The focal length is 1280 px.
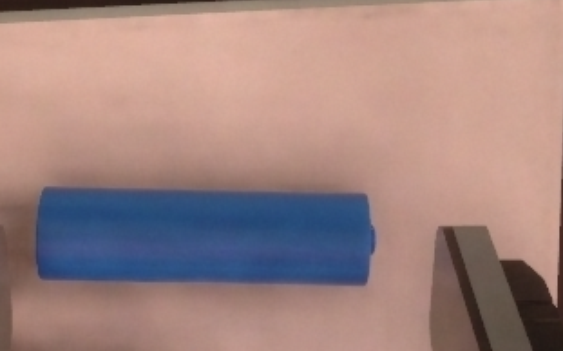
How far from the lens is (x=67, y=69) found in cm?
19.1

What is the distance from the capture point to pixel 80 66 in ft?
0.626

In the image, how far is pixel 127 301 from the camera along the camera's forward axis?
0.681 ft

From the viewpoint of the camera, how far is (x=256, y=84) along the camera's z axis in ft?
0.633

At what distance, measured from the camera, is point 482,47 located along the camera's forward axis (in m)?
0.192

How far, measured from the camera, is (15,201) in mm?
200

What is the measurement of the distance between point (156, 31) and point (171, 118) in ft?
0.046

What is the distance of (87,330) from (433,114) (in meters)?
0.066

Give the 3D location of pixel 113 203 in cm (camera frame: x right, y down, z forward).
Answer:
(-2.5, 0.4, 18.9)

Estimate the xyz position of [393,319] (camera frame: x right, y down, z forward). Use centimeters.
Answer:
(1.8, 2.3, 21.0)

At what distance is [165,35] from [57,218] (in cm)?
3.1

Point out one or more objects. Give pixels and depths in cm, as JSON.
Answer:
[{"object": "thin blue cylinder", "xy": [248, 237], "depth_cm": 18.8}]

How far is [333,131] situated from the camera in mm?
196

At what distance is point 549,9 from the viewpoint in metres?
0.190

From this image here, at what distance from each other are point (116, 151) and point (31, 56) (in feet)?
0.065
